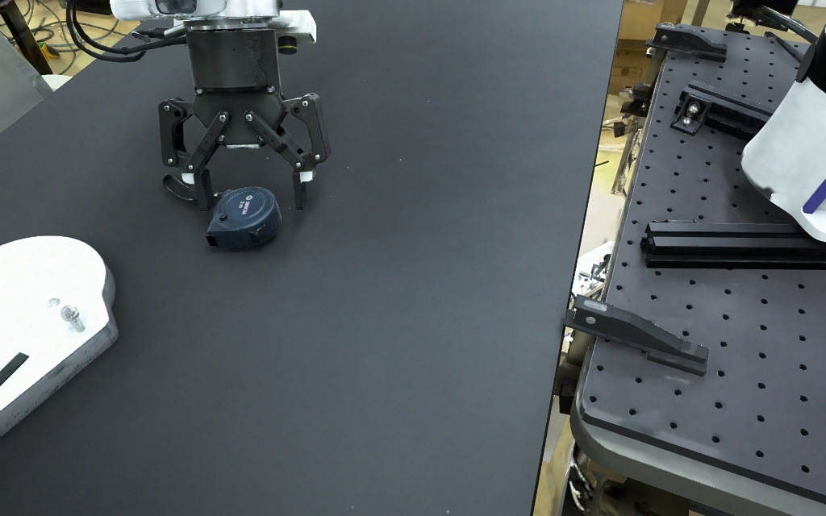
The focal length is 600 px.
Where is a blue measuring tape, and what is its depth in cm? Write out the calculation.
Location: (260, 222)
Endpoints: (213, 218), (280, 215)
Size in pixels = √((280 − 213)² + (218 − 215)²) = 67 px
Actual size ≈ 6.3 cm
Depth = focal length × actual size / size in pixels = 600 × 6.3 / 67 = 56.4 cm
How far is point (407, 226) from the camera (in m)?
0.606
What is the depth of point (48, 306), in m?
0.514
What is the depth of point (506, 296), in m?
0.543
